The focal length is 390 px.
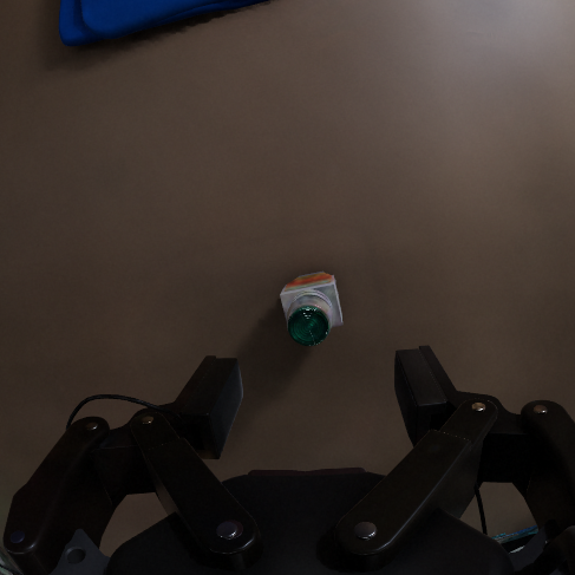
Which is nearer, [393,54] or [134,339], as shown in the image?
[393,54]

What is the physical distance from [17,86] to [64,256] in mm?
182

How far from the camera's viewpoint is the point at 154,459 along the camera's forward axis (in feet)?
0.285

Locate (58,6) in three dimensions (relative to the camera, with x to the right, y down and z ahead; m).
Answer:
(-0.235, -0.264, 0.261)

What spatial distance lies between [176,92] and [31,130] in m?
0.159

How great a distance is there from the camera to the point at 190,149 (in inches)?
11.16

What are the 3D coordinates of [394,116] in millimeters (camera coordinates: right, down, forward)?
(77, -128, 259)

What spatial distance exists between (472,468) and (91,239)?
1.081 feet

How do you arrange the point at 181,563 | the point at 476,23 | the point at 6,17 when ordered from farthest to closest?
1. the point at 6,17
2. the point at 476,23
3. the point at 181,563

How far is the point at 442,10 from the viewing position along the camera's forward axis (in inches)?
9.08

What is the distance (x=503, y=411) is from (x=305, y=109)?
244 mm

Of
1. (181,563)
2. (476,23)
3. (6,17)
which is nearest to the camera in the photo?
(181,563)

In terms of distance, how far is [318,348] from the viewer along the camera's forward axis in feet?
1.025

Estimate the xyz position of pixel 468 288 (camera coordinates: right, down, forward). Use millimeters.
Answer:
(144, 2, 285)

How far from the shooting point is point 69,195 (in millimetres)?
305

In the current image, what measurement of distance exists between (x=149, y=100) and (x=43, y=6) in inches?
7.38

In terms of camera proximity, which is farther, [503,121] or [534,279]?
[534,279]

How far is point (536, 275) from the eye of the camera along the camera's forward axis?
275 millimetres

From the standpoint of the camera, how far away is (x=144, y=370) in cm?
33.8

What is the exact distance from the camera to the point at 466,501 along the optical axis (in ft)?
0.293

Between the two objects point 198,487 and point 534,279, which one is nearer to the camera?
point 198,487

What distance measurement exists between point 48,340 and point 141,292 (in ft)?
0.439

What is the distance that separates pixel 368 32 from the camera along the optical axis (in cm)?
24.4
